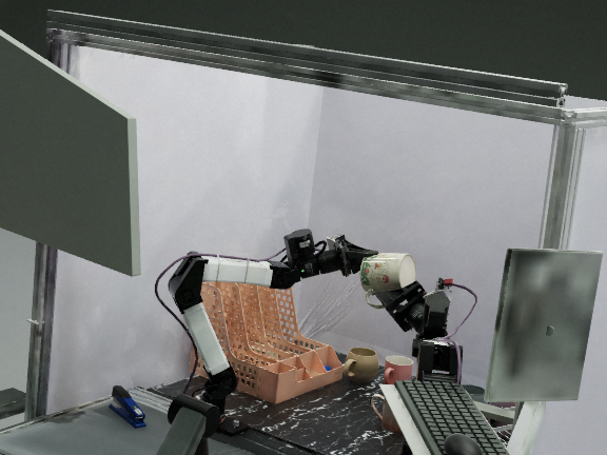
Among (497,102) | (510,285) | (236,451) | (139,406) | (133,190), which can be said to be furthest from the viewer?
(139,406)

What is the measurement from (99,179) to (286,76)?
1.400 ft

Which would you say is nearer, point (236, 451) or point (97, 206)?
point (97, 206)

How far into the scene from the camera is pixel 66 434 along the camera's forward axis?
257.4 cm

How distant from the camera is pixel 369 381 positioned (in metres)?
3.17

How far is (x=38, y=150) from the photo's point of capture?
7.059ft

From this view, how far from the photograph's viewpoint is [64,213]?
2.13 m

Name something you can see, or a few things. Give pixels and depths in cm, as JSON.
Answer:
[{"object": "beige cup", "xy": [356, 370], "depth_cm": 311.5}, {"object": "orange plastic organizer", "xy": [273, 383], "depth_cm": 290.5}]

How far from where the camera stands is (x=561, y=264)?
1.63 m

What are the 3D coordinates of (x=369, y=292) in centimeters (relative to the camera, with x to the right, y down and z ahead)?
(16.6, 16.4, 266.9)

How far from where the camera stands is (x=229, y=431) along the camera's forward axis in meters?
2.66

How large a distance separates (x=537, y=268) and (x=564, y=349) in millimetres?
150

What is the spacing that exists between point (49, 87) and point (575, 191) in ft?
3.41

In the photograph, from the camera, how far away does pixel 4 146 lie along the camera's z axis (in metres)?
2.21

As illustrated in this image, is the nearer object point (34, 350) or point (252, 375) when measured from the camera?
point (34, 350)

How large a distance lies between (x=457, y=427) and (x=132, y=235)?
0.72m

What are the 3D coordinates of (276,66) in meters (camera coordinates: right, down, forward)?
(-0.055, -0.328, 2.161)

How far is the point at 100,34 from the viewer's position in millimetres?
2363
